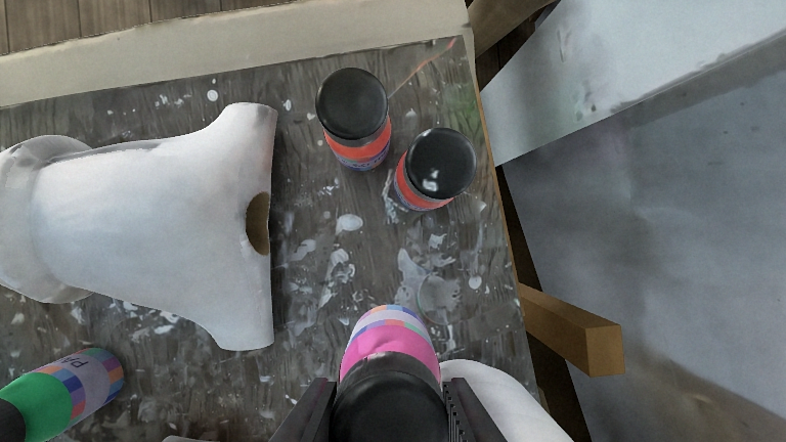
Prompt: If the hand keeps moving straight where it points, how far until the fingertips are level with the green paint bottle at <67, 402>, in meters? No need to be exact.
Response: 0.09 m

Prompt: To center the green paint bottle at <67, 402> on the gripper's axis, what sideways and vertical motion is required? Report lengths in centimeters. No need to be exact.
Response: 18 cm to the left / 4 cm down

